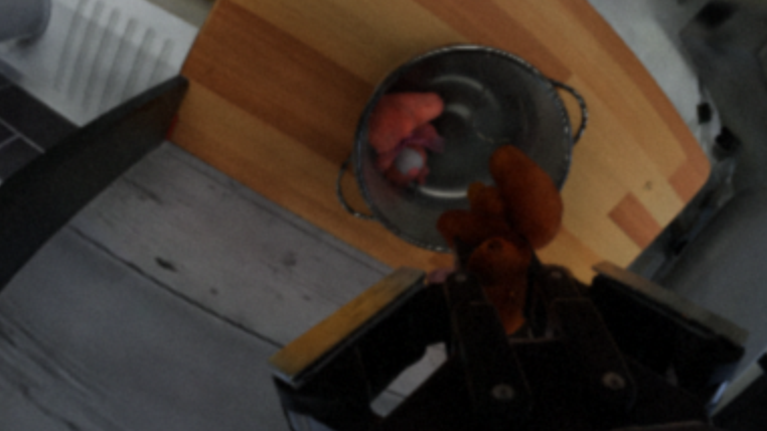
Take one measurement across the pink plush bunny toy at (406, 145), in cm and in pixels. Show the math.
Real size: about 5.8 cm
Edges: (406, 92), (406, 184)
Size in pixels = 184 - 92 = 92 px
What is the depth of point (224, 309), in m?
0.183
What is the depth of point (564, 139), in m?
0.199
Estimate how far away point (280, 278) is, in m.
0.226
